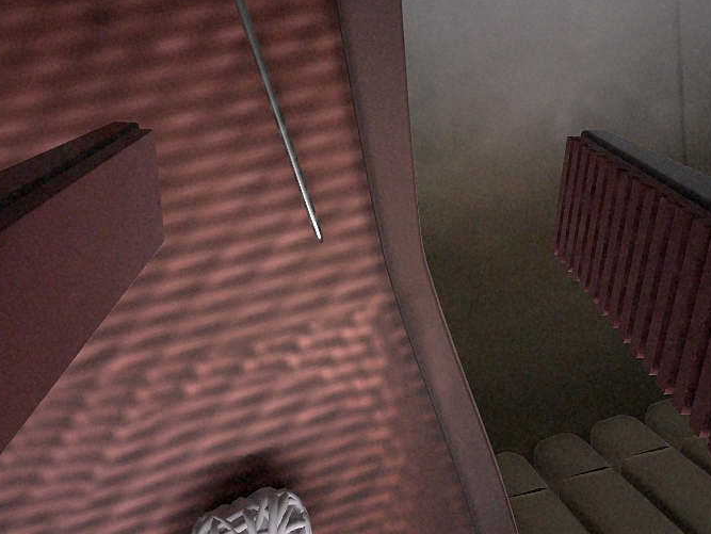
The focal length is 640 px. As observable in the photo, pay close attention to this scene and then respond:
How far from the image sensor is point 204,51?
15.1 cm

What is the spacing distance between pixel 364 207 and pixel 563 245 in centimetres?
6.7

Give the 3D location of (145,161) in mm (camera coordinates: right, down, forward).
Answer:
(-35, -18, 108)

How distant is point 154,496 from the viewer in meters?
0.177

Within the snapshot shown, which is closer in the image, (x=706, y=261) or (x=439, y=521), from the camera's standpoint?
(x=706, y=261)

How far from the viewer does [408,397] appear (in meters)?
0.187

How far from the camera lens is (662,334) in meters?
0.078

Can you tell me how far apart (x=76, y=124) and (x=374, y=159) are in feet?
0.237

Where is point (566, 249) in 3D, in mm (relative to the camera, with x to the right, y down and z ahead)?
(37, -3, 114)

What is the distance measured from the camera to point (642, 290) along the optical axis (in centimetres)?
8.3

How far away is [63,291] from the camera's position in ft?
0.254

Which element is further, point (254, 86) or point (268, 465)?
point (268, 465)

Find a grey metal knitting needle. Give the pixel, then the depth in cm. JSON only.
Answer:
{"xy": [255, 52], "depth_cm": 15.1}

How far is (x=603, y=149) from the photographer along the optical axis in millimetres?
103

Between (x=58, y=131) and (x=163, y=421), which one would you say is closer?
(x=58, y=131)

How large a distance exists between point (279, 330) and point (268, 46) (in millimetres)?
73

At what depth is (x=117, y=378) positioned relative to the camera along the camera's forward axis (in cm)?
16.7

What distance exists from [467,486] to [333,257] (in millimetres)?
85
